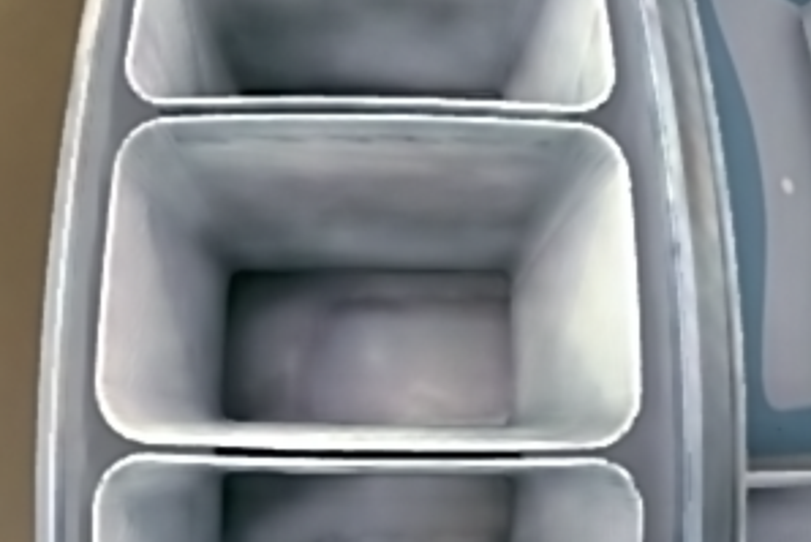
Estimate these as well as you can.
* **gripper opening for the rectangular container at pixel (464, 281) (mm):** 56
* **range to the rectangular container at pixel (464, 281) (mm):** 212
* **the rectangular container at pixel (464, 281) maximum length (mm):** 93
